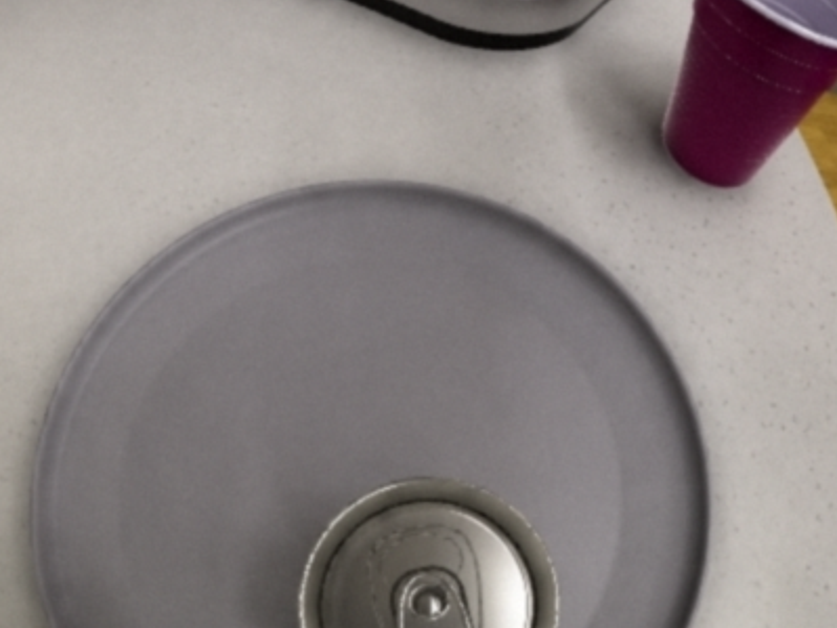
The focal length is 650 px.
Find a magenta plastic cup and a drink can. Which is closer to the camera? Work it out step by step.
Magenta plastic cup: pixel (766, 68), depth ≈ 21.5 cm
Drink can: pixel (401, 561), depth ≈ 13.0 cm
Comparison: 13.0 < 21.5
Closer to the camera: drink can
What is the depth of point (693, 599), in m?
0.207
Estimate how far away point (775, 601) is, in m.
0.221
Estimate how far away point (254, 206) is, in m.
0.274
